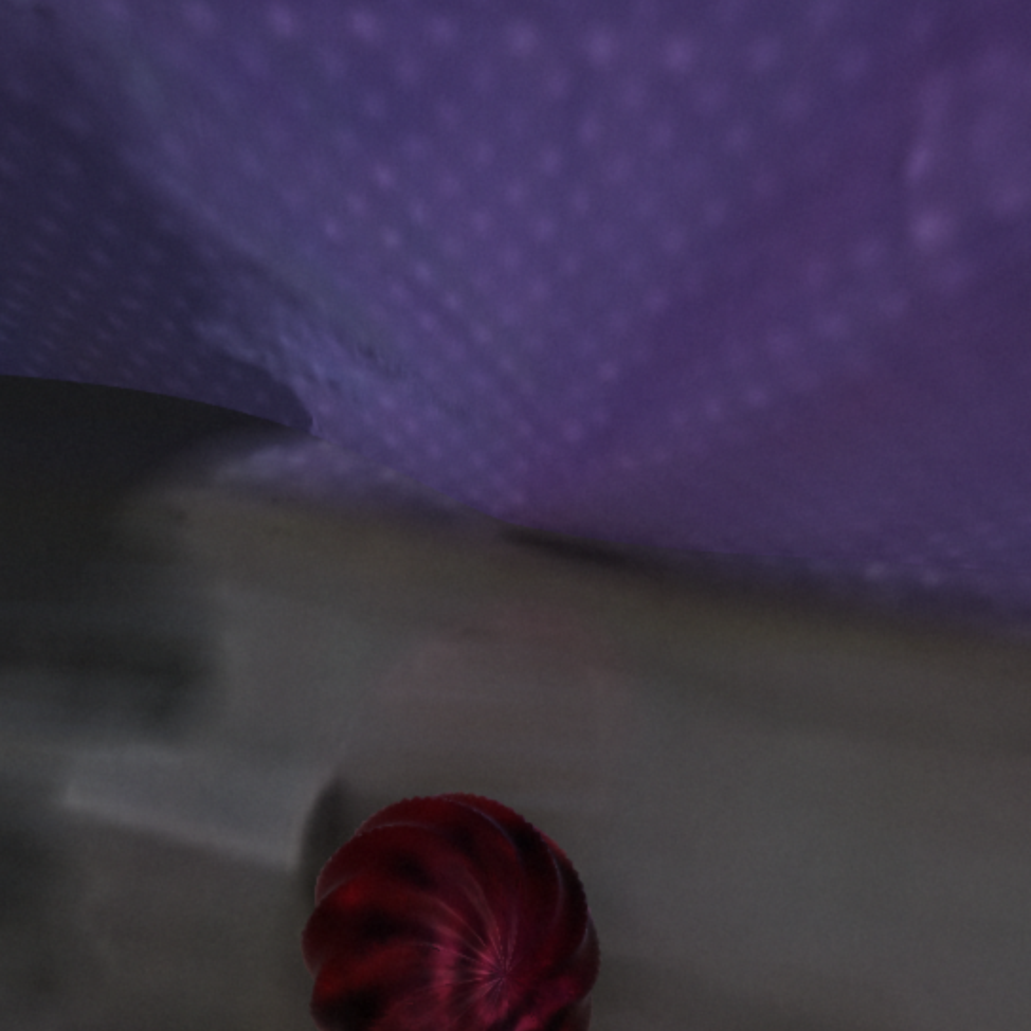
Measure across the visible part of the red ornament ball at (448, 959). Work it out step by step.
Physical size ≈ 5.6 cm
Edges: (313, 979), (598, 937)
Apparent size = √((598 − 313)² + (979 − 937)²) = 288 px
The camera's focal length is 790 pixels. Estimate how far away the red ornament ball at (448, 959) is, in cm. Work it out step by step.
Distance = focal length × physical size / apparent size = 790 × 5.6 / 288 = 15.4 cm
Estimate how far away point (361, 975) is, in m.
0.140
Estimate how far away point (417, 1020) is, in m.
0.135
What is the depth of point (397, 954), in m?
0.138
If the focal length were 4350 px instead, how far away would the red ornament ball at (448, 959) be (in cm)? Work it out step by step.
Distance = focal length × physical size / apparent size = 4350 × 5.6 / 288 = 84.6 cm
